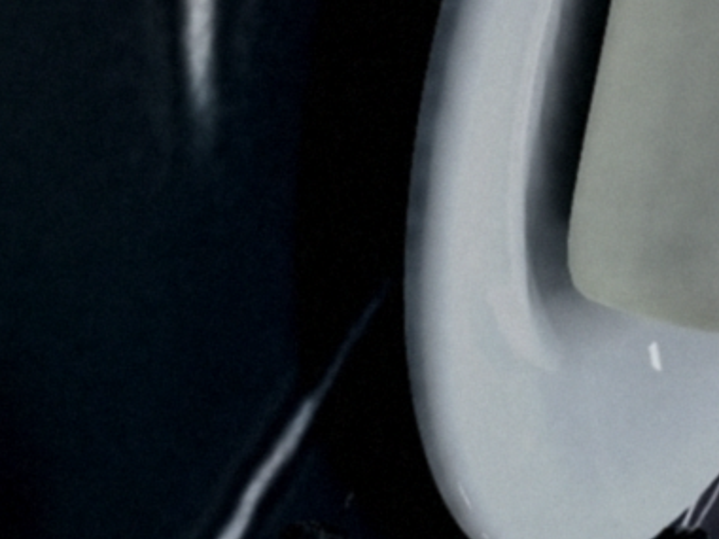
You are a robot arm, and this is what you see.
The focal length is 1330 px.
Of the surface at (120, 252) and the surface at (566, 118), the one with the larger depth is the surface at (566, 118).
The surface at (93, 137) sits 0.11 meters from the camera.
The surface at (504, 407) sits 0.16 meters from the camera.
The surface at (543, 386) has a depth from the camera of 0.17 meters.
Looking through the camera, the surface at (426, 142) is about 0.12 meters away.
